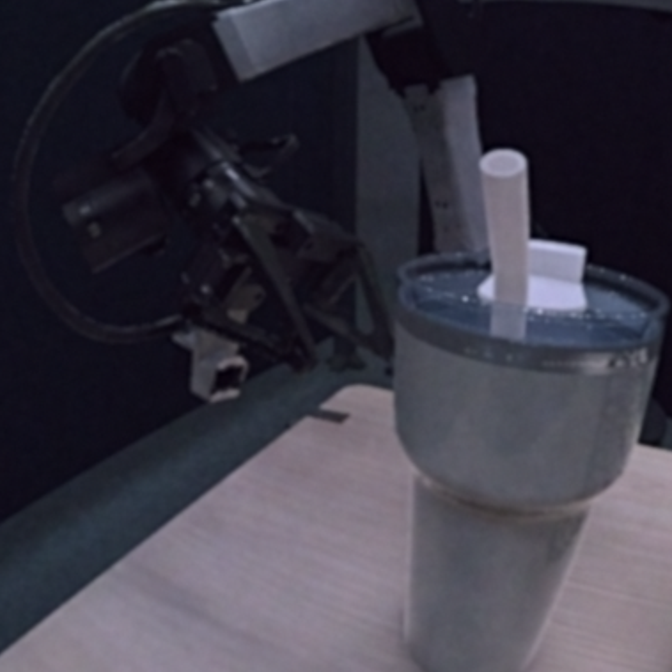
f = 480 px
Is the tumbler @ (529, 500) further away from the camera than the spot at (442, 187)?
no
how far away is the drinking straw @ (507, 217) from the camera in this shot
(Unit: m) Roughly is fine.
0.11
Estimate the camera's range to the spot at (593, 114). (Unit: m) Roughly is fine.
1.42
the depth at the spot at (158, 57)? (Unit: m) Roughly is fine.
0.24
